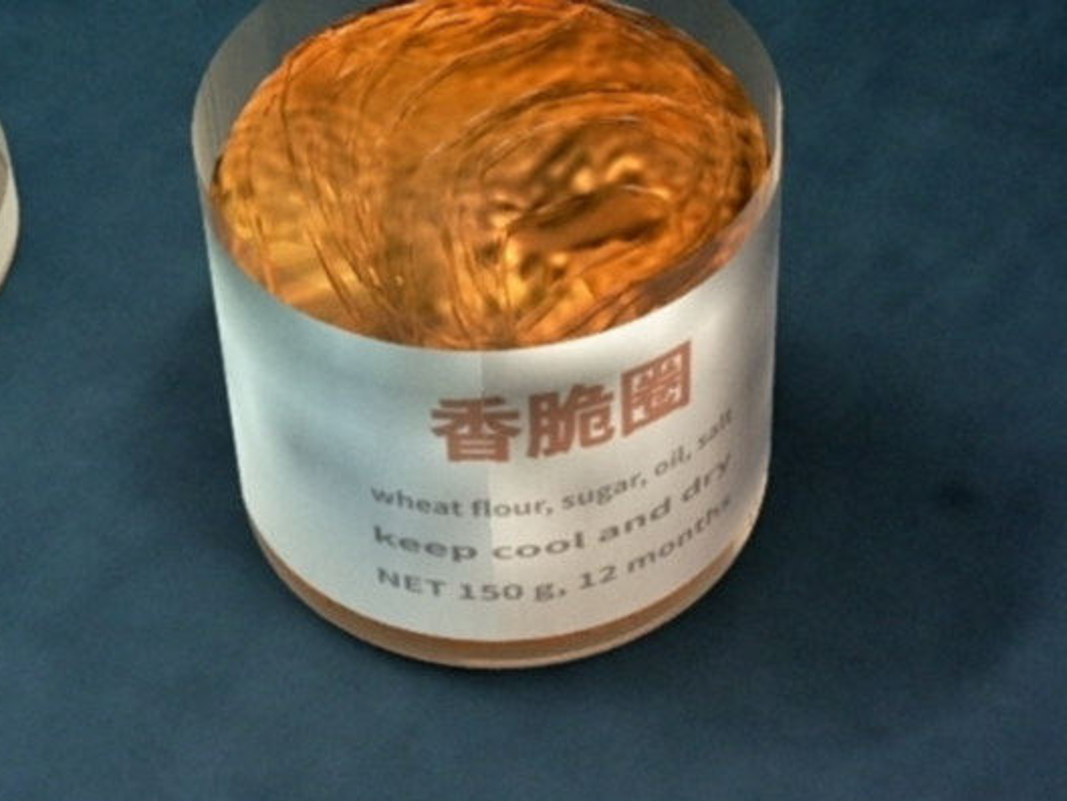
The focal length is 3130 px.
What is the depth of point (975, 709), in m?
0.45
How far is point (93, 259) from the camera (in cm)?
51.7
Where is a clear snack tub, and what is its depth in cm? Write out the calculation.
Pixel: (521, 374)
Opposite edges: (219, 333), (774, 333)
Apparent size = 774 - 219 = 555 px
Actual size ≈ 7.6 cm
Distance from the camera = focal length · actual size / apparent size = 3130 · 7.6 / 555 = 42.9 cm
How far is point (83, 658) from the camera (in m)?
0.46
